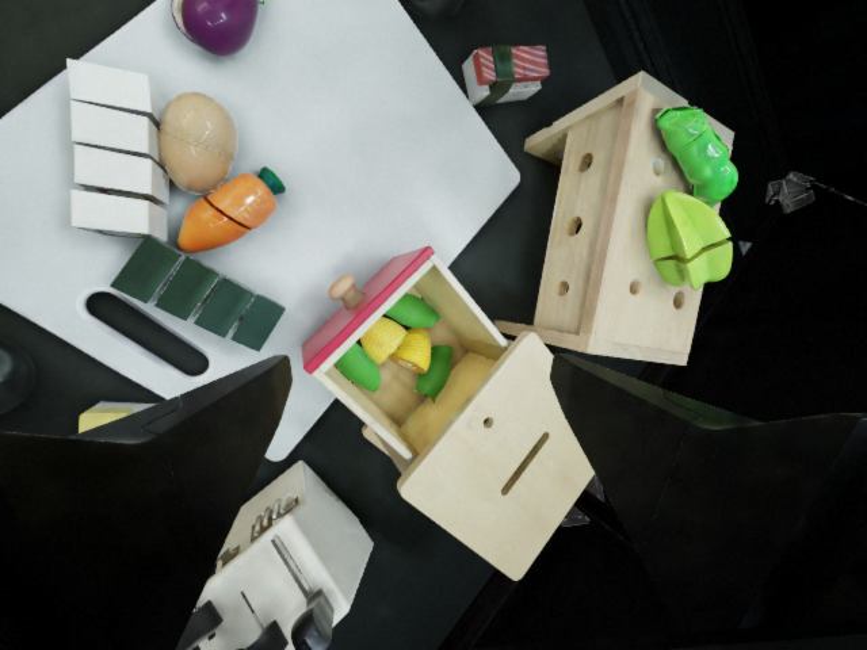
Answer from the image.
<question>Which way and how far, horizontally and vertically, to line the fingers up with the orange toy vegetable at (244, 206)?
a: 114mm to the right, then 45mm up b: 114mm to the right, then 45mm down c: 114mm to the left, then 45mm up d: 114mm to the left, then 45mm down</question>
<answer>c</answer>
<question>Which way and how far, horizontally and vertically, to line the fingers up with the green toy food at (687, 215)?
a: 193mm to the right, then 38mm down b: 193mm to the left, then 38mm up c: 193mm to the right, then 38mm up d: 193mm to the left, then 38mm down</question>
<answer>c</answer>
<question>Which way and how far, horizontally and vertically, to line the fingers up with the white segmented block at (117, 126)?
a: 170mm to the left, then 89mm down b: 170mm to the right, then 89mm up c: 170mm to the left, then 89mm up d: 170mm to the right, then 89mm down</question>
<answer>c</answer>
